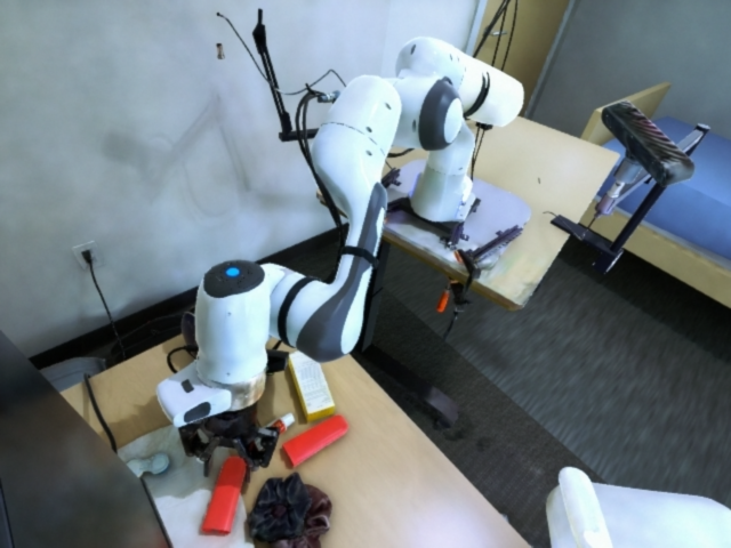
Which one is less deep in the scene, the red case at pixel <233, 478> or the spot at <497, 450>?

the red case at pixel <233, 478>

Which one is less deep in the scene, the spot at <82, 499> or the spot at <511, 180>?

the spot at <82, 499>

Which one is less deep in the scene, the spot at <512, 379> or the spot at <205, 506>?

the spot at <205, 506>

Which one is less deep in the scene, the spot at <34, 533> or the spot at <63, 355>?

the spot at <34, 533>

